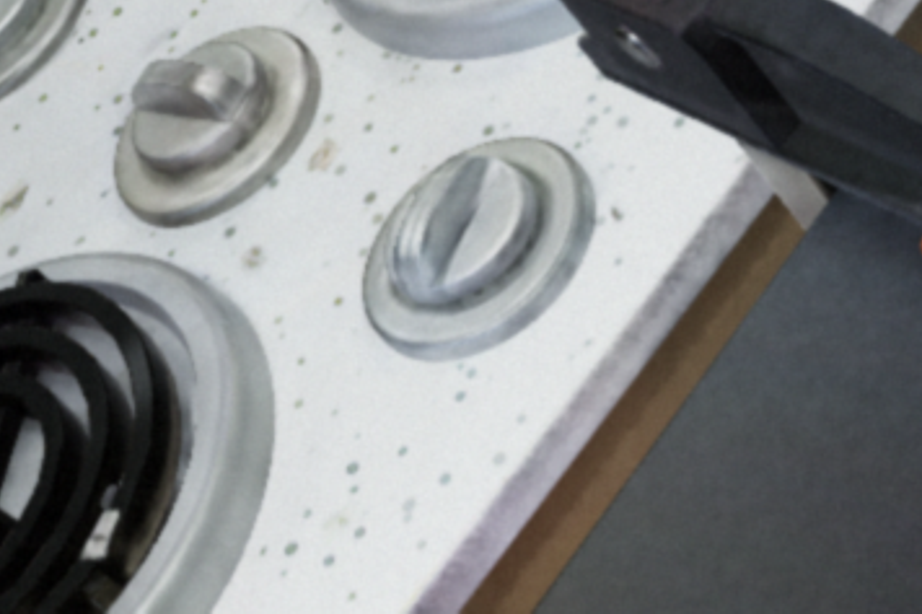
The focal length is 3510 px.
How wide is the hob knob seen at (426, 252), for grasping purposes? Give it in centimetres. Just the number. -> 3.4
Can you tell how far the hob knob seen at (426, 252) is from the camera? Give it in centimetres. Just the number. -> 70.4
